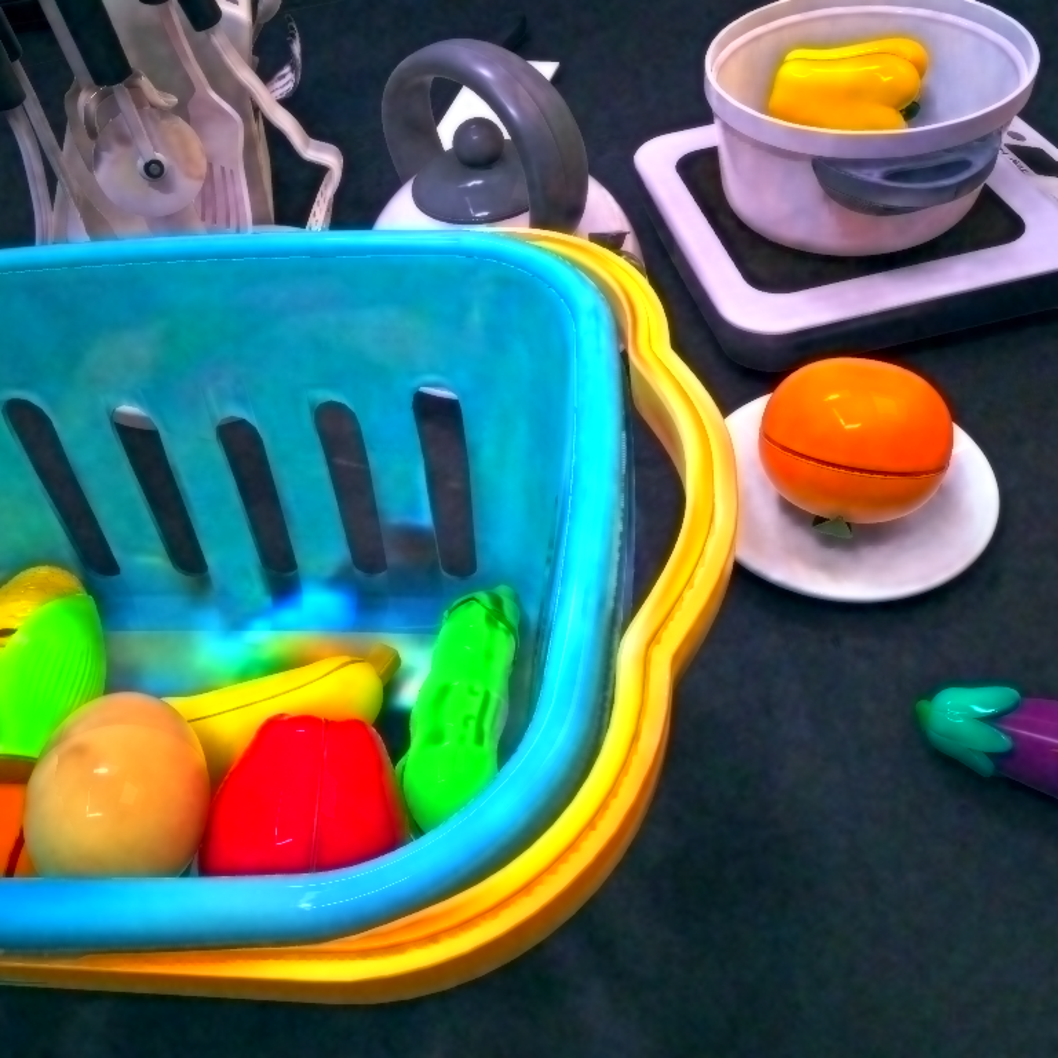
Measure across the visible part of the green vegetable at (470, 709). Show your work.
Real size ≈ 2.6 cm
Edges: (417, 700), (506, 716)
Size in pixels = √((506 - 417)² + (716 - 700)²) = 90 px
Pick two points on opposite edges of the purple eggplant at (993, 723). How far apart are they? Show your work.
Real size ≈ 2.4 cm
Edges: (980, 773), (1004, 687)
Size in pixels = √((1004 - 980)² + (773 - 687)²) = 89 px
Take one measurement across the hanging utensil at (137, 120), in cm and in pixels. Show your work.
Real size ≈ 6.8 cm
Edges: (111, 20), (163, 215)
Size in pixels = √((163 - 111)² + (215 - 20)²) = 202 px
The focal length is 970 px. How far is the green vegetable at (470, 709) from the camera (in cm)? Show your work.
Distance = focal length · real size / size in pixels = 970 · 2.6 / 90 = 28.0 cm
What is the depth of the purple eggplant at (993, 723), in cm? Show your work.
Distance = focal length · real size / size in pixels = 970 · 2.4 / 89 = 26.2 cm
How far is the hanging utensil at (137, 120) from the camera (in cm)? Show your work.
Distance = focal length · real size / size in pixels = 970 · 6.8 / 202 = 32.7 cm
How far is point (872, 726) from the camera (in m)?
0.286
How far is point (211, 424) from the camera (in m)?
0.294
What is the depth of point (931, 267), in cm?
36.9
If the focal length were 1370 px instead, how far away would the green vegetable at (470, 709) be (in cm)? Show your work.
Distance = focal length · real size / size in pixels = 1370 · 2.6 / 90 = 39.6 cm
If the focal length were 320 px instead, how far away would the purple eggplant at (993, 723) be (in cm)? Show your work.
Distance = focal length · real size / size in pixels = 320 · 2.4 / 89 = 8.6 cm
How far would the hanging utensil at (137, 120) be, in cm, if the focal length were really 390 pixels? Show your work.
Distance = focal length · real size / size in pixels = 390 · 6.8 / 202 = 13.1 cm
